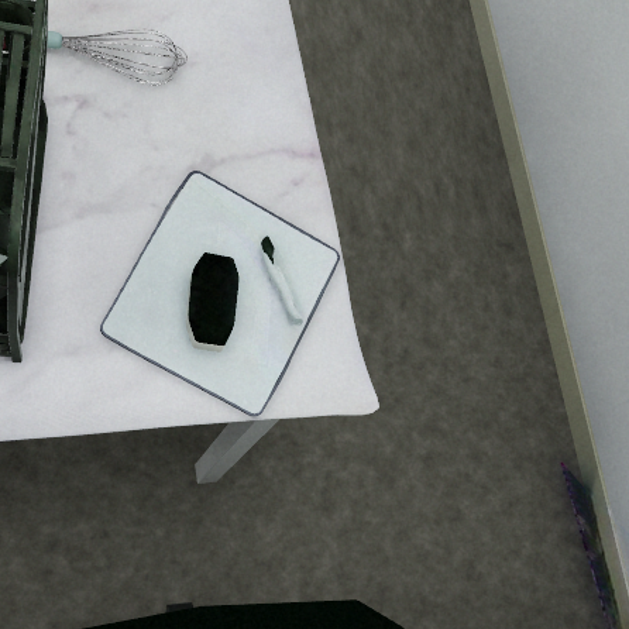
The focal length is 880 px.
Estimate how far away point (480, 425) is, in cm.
191.2
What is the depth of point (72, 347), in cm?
101.4
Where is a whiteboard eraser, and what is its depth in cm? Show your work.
Position in the image: (208, 333)
Endpoints: (206, 350), (216, 254)
Size in the image = sqrt((216 - 206)^2 + (350 - 254)^2) = 97 px
Actual size ≈ 12.1 cm
Distance from the camera = focal length * actual size / size in the image = 880 * 12.1 / 97 = 109.8 cm
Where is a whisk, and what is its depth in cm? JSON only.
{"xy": [54, 40], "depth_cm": 112.7}
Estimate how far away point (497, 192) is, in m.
2.157
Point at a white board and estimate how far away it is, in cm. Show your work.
Position in the image: (154, 289)
Endpoints: (143, 249), (301, 337)
Size in the image = sqrt((301 - 143)^2 + (337 - 249)^2) = 181 px
Actual size ≈ 22.2 cm
Distance from the camera = focal length * actual size / size in the image = 880 * 22.2 / 181 = 107.9 cm
